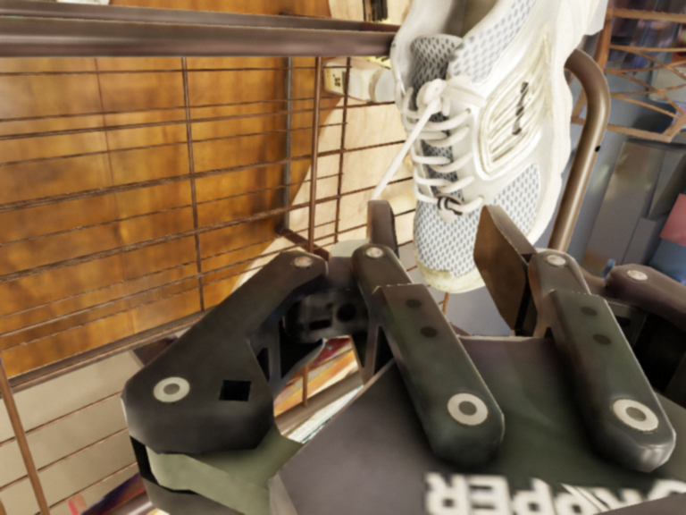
**Question:** Which of the spot at (x=173, y=42) and the spot at (x=451, y=465) is at the front, depth-wise?
**Answer:** The spot at (x=451, y=465).

**Question:** Distance, the wire shoe rack seen at (x=190, y=32) to the spot at (x=524, y=318)? Roughly is fine.
**Answer:** About 0.19 meters.

**Question:** i need the depth for the spot at (x=202, y=255)
Roughly is fine.
**Answer:** About 0.65 meters.

**Question:** Find the distance between the spot at (x=74, y=152) and the spot at (x=397, y=510). Roughly is fine.
**Answer:** About 0.54 meters.

**Question:** From the camera, how far is the spot at (x=524, y=318)? Roughly is fine.
**Answer:** About 0.13 meters.

